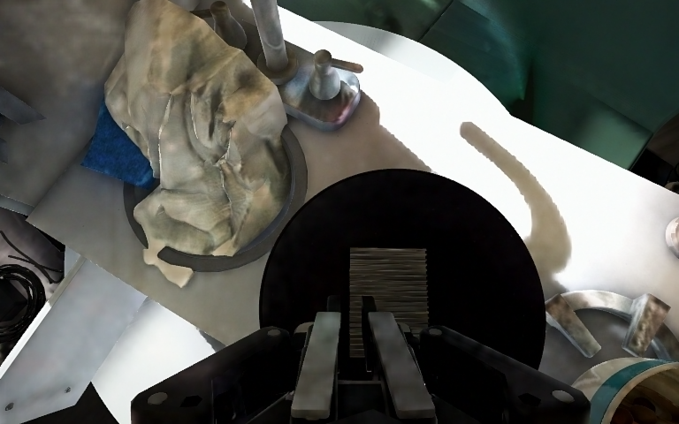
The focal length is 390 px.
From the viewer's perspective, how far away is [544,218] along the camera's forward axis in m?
0.341

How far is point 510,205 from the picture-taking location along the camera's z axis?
0.345 metres

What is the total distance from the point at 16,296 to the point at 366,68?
1.683m

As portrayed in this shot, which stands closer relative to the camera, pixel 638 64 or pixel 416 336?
pixel 416 336

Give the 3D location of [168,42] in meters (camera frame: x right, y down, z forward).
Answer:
(-0.127, -0.125, 0.291)

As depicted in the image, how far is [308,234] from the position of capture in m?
0.278

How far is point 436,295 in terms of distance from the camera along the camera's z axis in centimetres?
29.6

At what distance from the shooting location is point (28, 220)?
1.131 feet

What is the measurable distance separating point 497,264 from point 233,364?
7.91 inches

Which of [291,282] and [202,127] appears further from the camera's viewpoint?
[202,127]

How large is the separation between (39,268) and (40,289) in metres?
0.083

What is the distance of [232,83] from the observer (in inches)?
12.09

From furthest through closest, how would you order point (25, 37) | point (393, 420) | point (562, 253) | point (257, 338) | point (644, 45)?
point (644, 45) > point (562, 253) > point (25, 37) > point (257, 338) > point (393, 420)

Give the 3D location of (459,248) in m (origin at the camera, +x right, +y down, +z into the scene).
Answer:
(0.089, 0.027, 0.292)

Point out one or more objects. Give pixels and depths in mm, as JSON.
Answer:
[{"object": "blue sponge", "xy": [109, 157], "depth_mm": 337}, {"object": "beige cloth", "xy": [174, 120], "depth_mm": 296}]

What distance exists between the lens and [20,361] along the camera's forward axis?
0.414 metres

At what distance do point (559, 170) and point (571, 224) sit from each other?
5.1cm

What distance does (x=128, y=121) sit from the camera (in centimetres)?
32.4
